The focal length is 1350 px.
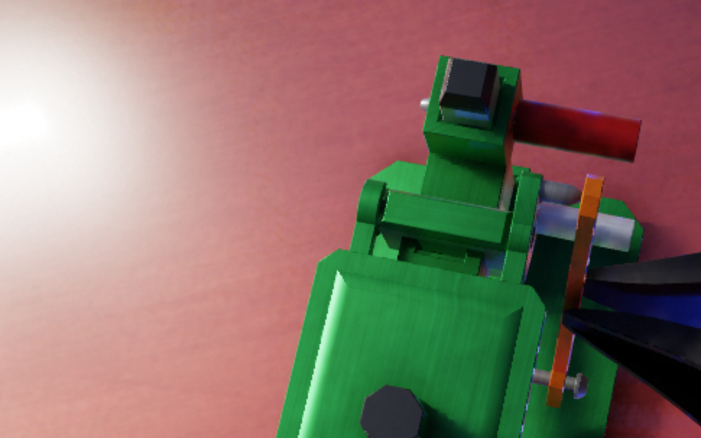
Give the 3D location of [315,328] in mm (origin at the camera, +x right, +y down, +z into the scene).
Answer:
(-10, 31, 379)

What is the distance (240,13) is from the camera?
58.7 cm

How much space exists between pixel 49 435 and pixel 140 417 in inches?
1.51

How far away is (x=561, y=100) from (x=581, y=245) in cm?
18.0

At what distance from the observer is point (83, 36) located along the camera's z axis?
1.955ft

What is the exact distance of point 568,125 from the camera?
1.278 ft

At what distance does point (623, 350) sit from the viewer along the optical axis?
0.416m

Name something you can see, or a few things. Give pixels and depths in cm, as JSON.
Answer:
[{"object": "link", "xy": [578, 279], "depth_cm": 39.9}, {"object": "green lid", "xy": [448, 427], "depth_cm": 36.4}, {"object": "pin", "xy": [612, 129], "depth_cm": 38.7}]

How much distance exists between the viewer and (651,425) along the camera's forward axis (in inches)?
20.08

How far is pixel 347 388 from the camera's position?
0.371 meters

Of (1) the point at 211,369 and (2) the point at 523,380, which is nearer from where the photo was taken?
(2) the point at 523,380

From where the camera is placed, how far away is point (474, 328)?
14.56 inches

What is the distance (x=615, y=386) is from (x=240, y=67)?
20.7cm

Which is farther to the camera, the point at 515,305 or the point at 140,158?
the point at 140,158

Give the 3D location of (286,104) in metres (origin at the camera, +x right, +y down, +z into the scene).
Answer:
(-0.027, -0.048, 0.571)

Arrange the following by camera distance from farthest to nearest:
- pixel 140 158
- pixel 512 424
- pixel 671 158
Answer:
pixel 140 158 → pixel 671 158 → pixel 512 424

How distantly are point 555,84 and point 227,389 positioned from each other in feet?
0.600

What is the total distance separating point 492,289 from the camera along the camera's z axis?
37.4 cm
